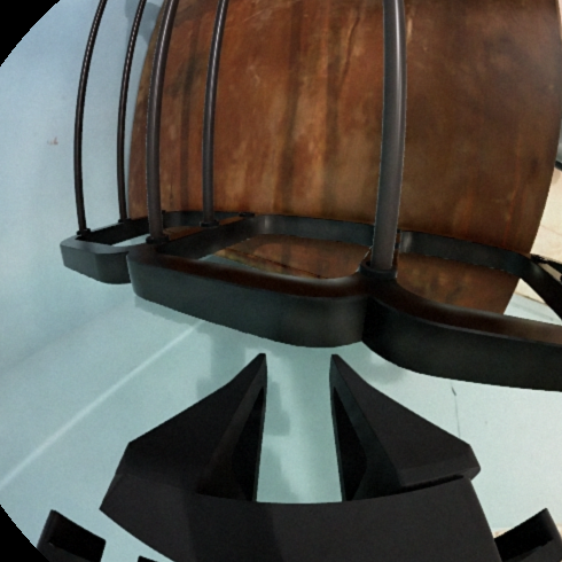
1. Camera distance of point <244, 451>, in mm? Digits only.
83
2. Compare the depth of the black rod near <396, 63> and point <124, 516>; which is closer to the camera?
point <124, 516>
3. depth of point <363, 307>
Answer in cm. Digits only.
9.4
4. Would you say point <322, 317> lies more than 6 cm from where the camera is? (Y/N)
Y.
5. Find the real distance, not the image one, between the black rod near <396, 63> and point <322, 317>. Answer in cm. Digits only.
10.9
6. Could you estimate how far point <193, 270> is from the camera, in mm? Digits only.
116
